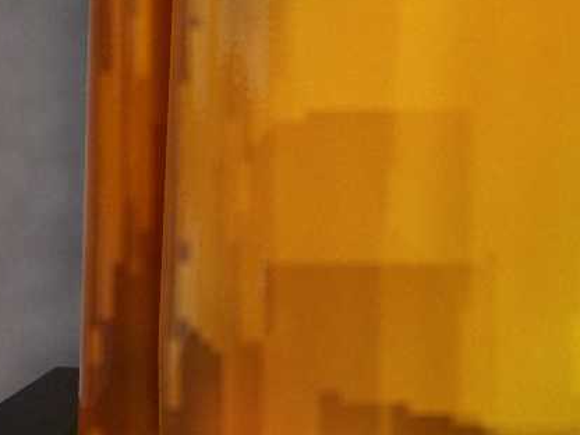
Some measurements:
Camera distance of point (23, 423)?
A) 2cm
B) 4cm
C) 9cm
C) 9cm

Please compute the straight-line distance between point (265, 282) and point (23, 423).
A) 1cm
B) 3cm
B) 3cm

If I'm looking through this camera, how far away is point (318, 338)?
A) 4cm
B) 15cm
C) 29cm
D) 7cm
D) 7cm

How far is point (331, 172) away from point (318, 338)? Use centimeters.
1cm

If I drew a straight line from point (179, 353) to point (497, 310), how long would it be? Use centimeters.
2cm

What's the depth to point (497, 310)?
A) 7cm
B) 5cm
A) 7cm

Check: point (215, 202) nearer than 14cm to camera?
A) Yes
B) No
A) Yes

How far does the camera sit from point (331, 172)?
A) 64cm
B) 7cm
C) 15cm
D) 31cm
B) 7cm

